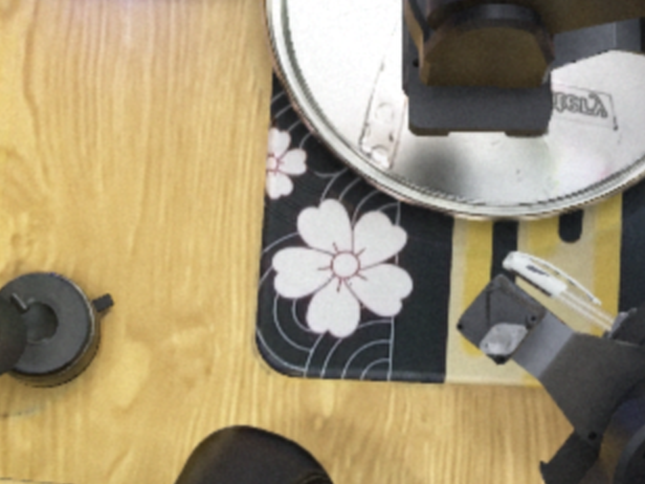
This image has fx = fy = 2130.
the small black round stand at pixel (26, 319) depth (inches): 43.4
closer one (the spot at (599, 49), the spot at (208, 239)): spot at (599, 49)
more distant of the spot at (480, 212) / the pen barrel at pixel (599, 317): spot at (480, 212)
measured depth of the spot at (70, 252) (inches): 44.7
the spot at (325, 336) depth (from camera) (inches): 43.7
